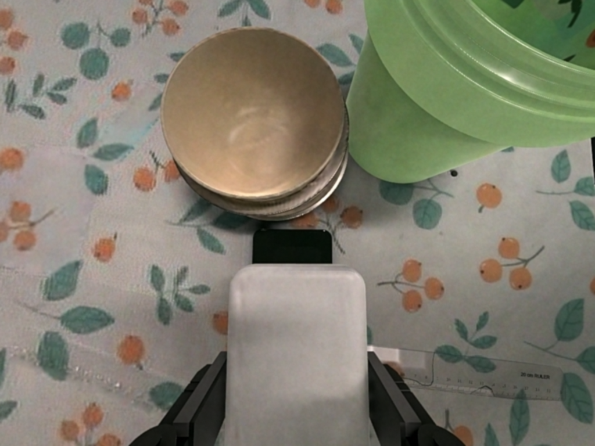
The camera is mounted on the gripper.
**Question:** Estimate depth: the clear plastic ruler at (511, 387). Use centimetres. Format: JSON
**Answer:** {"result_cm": 16}

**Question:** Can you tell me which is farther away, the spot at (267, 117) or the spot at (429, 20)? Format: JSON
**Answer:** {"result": "spot at (267, 117)"}

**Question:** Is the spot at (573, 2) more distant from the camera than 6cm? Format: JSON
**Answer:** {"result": true}

